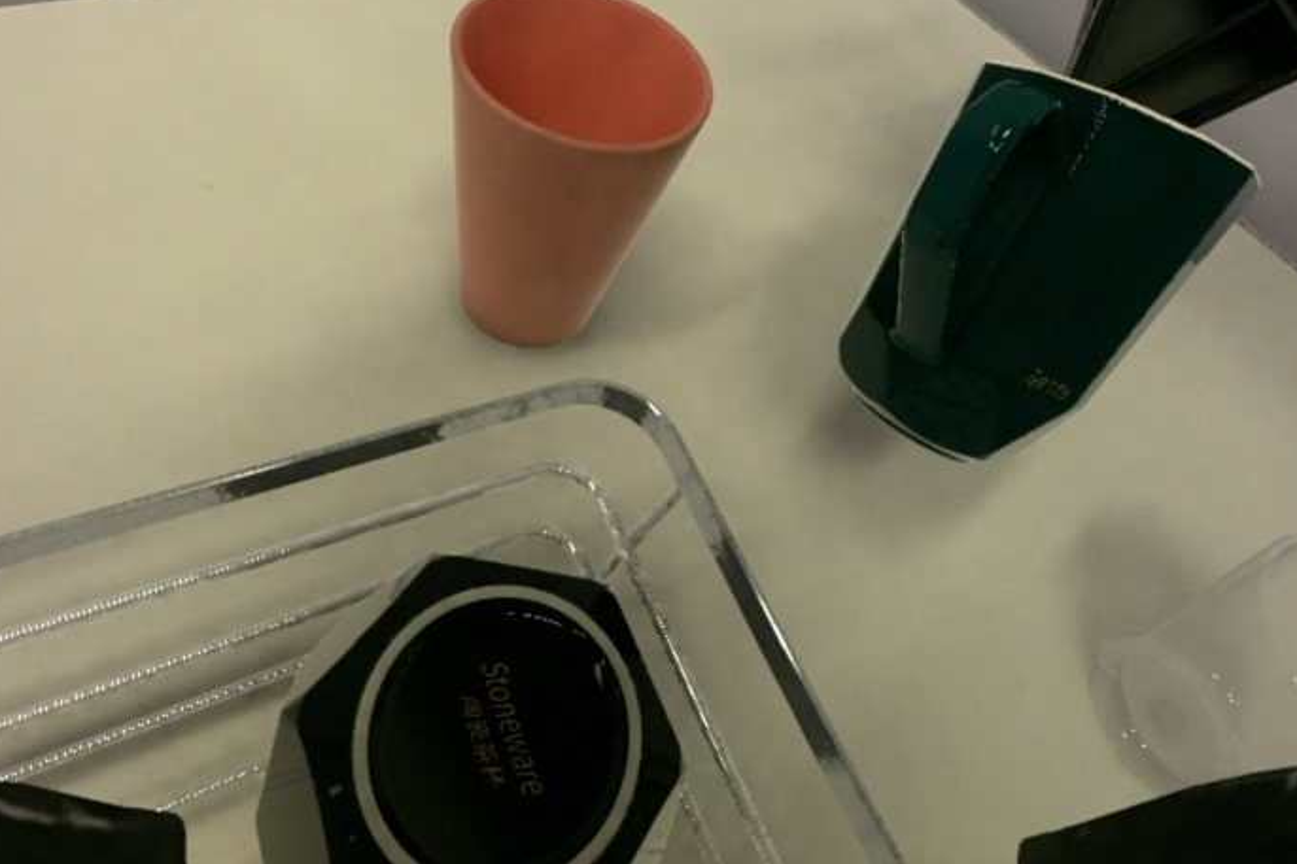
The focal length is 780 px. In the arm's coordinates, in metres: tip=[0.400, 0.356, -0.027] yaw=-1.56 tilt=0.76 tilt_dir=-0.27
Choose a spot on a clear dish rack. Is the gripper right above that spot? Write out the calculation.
Clear dish rack: at (832, 764)
Where the gripper would land: (514, 845)
Gap right in the image: about 0.066 m
Gap up in the image: about 0.015 m
Image right, in the arm's axes = (cos(yaw), sin(yaw)) = (cos(-1.56), sin(-1.56)) = (0.011, -1.000)
Image up, in the arm's axes = (-sin(yaw), cos(yaw)) = (1.000, 0.011)
Move = gap right * image right + gap up * image up = 0.066 * (0.011, -1.000) + 0.015 * (1.000, 0.011) = (0.016, -0.066) m
New position = tip + move = (0.400, 0.356) + (0.016, -0.066) = (0.416, 0.290) m
Length of the move = sqrt(0.016^2 + (-0.066)^2) = 0.068 m
Lined up (within 0.02 m)? 0.068 >= 0.02, so no
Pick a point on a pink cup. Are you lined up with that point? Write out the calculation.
Pink cup: at (539, 210)
Where the gripper would land: (514, 845)
Gap right in the image: about 0.000 m
Gap up in the image: about 0.176 m
Image right, in the arm's axes = (cos(yaw), sin(yaw)) = (cos(-1.56), sin(-1.56)) = (0.011, -1.000)
Image up, in the arm's axes = (-sin(yaw), cos(yaw)) = (1.000, 0.011)
Move = gap right * image right + gap up * image up = 0.000 * (0.011, -1.000) + 0.176 * (1.000, 0.011) = (0.176, 0.002) m
New position = tip + move = (0.400, 0.356) + (0.176, 0.002) = (0.576, 0.358) m
Length of the move = sqrt(0.176^2 + 0.002^2) = 0.176 m
Lined up (within 0.02 m)? 0.176 >= 0.02, so no
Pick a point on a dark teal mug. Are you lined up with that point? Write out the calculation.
Dark teal mug: at (957, 311)
Where the gripper would land: (514, 845)
Gap right in the image: about 0.119 m
Gap up in the image: about 0.131 m
Image right, in the arm's axes = (cos(yaw), sin(yaw)) = (cos(-1.56), sin(-1.56)) = (0.011, -1.000)
Image up, in the arm's axes = (-sin(yaw), cos(yaw)) = (1.000, 0.011)
Move = gap right * image right + gap up * image up = 0.119 * (0.011, -1.000) + 0.131 * (1.000, 0.011) = (0.132, -0.118) m
New position = tip + move = (0.400, 0.356) + (0.132, -0.118) = (0.532, 0.238) m
Length of the move = sqrt(0.132^2 + (-0.118)^2) = 0.177 m
Lined up (within 0.02 m)? 0.177 >= 0.02, so no
